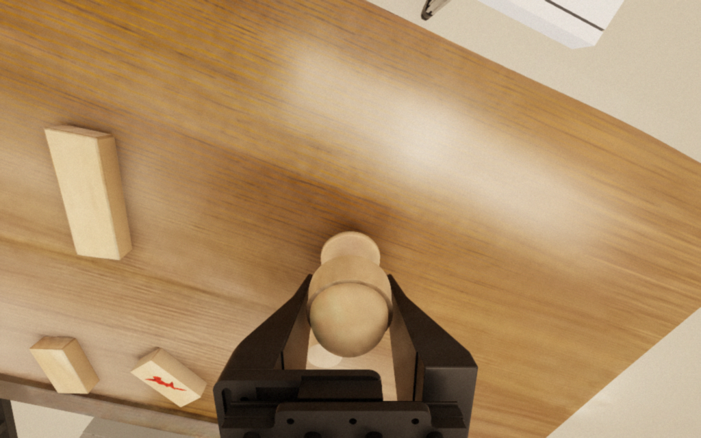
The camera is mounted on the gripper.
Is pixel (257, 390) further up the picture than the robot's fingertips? No
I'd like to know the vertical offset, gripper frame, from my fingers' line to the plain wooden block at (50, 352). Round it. 9 cm down
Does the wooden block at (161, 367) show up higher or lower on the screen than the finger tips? Lower
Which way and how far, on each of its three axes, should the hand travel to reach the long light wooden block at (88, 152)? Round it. 16 cm to the left, 8 cm up and 2 cm forward
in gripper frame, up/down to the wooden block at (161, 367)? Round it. 11 cm down
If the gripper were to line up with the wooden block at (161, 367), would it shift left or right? Left
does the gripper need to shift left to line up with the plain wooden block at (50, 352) Yes
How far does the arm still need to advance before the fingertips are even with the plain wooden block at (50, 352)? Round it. Roughly 5 cm
